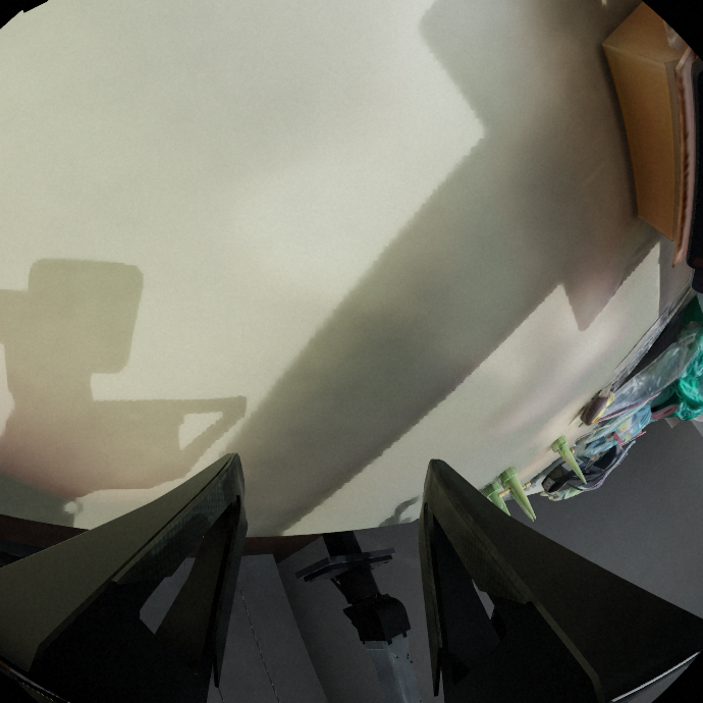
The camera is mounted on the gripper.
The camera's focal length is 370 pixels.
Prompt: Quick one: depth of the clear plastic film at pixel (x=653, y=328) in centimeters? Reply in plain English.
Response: The estimated depth of the clear plastic film at pixel (x=653, y=328) from the camera is 38.9 cm.

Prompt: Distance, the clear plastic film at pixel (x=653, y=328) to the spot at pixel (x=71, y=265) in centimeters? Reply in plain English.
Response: As the crow flies, the clear plastic film at pixel (x=653, y=328) to the spot at pixel (x=71, y=265) is 59.1 cm.

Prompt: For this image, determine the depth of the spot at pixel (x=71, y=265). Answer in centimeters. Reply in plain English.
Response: From where the picture was taken, the spot at pixel (x=71, y=265) is about 9.9 cm away.

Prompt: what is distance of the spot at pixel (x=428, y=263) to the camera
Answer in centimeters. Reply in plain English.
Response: The scene depth at the spot at pixel (x=428, y=263) is 16.4 cm.

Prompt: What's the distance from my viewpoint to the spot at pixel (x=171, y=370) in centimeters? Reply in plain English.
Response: From the lens, the spot at pixel (x=171, y=370) is about 15.1 cm away.

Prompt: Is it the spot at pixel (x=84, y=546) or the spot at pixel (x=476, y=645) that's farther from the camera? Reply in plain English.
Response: Between the spot at pixel (x=84, y=546) and the spot at pixel (x=476, y=645), the greater distance from the camera belongs to the spot at pixel (x=476, y=645).

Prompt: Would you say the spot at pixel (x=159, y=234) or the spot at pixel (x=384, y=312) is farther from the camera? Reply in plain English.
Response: Between the spot at pixel (x=159, y=234) and the spot at pixel (x=384, y=312), the one lying at greater depth is the spot at pixel (x=384, y=312).

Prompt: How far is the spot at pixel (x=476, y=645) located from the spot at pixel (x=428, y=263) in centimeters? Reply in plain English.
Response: From the spot at pixel (x=476, y=645) to the spot at pixel (x=428, y=263) it is 14.8 cm.

